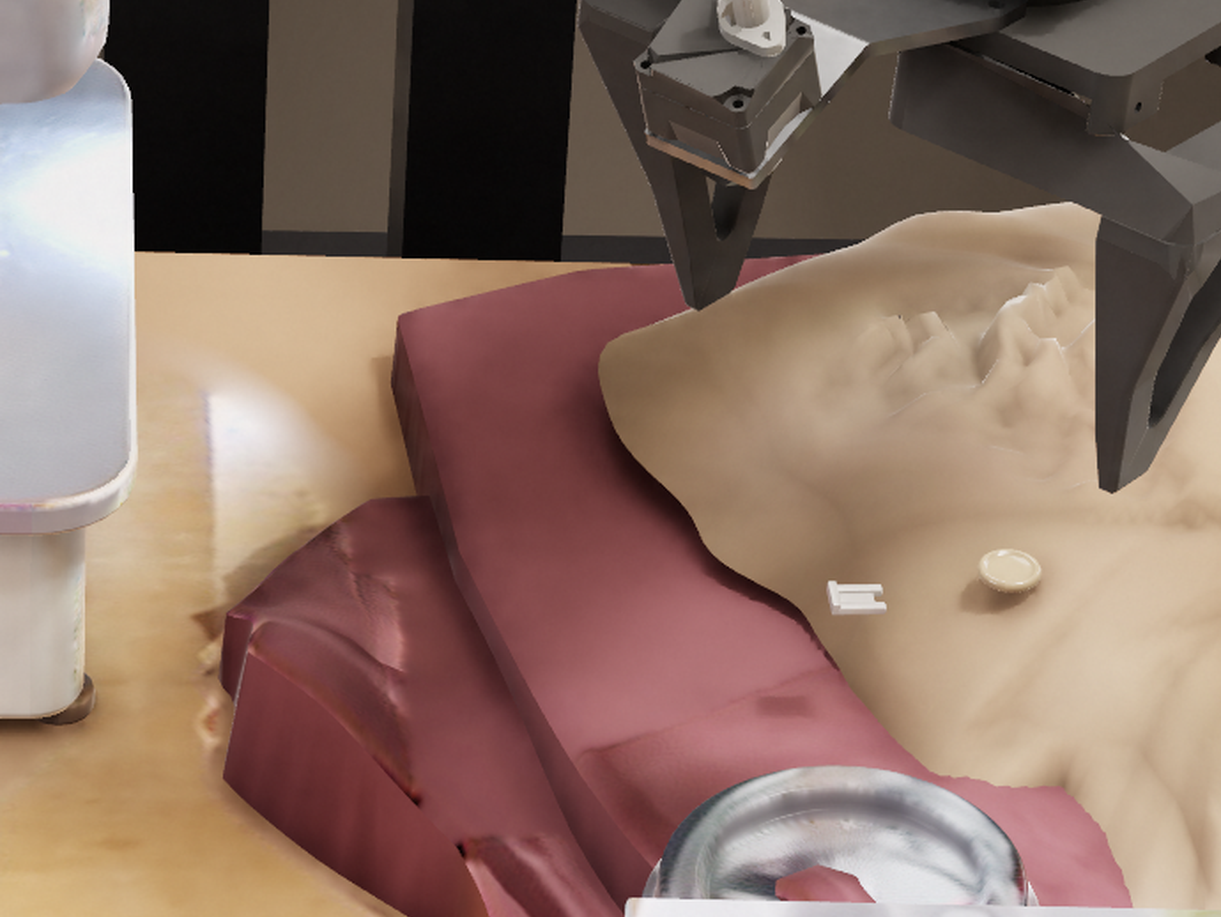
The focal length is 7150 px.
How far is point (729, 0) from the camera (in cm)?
132.5
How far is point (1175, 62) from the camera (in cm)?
138.2
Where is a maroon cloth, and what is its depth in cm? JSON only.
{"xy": [363, 606], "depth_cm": 161.1}
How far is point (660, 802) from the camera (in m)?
1.544
